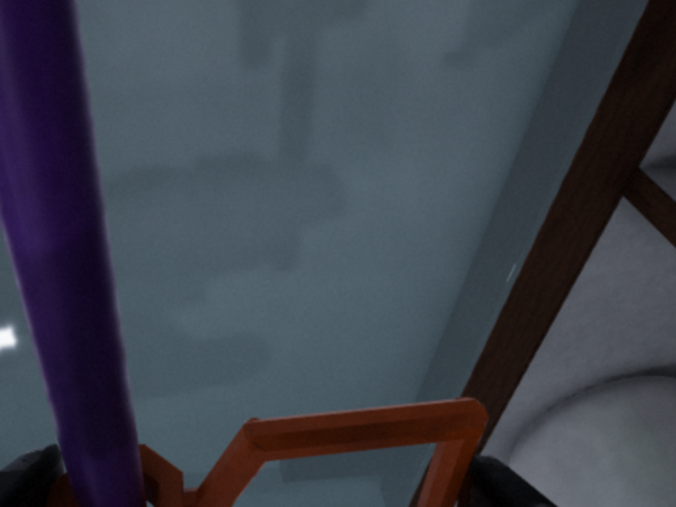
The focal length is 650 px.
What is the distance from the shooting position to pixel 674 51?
0.607 ft

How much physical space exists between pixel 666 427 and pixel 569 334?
5.3 centimetres

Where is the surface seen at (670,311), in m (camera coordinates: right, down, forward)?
(0.126, 0.022, 0.262)

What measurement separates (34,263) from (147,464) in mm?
57

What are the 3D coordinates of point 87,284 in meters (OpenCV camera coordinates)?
(-0.027, 0.003, 0.068)

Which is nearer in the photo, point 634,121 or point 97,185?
point 97,185

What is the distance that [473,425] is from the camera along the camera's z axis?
105 mm

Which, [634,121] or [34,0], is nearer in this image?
[34,0]

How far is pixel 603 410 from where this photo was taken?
10.79 inches

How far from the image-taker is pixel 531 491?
0.103 meters

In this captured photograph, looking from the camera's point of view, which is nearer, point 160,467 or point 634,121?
point 160,467

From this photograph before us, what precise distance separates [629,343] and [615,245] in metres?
0.060

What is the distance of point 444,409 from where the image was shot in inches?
4.13

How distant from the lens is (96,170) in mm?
63

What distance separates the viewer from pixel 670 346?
0.912 ft

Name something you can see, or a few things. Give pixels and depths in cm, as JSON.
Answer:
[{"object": "hook", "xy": [304, 440], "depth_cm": 9.9}, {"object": "rail", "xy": [34, 83], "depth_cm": 5.2}]

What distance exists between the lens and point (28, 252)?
0.063m
